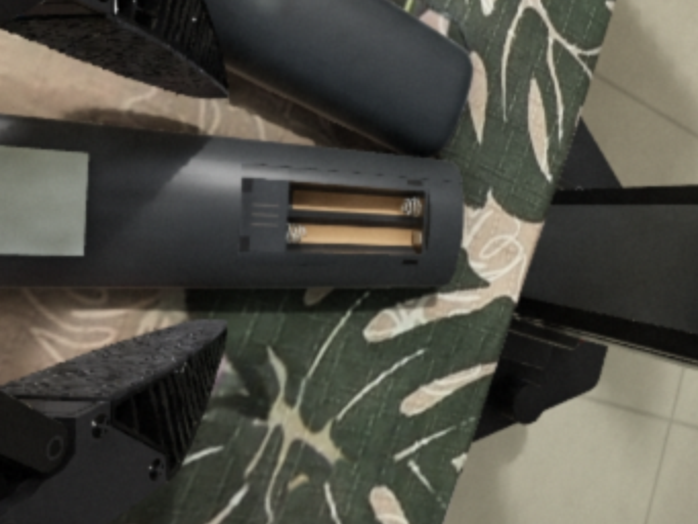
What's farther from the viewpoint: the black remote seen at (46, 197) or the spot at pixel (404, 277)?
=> The farther one is the spot at pixel (404, 277).
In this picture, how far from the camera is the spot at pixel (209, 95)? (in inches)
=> Roughly 7.6 in from the viewpoint.
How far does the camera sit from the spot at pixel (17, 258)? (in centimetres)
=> 18.6 cm or so.
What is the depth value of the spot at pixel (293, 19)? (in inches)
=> 7.7 in, roughly.
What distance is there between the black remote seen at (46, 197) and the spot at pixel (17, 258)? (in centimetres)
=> It's about 1.8 cm.
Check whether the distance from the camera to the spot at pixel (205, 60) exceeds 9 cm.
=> Yes.
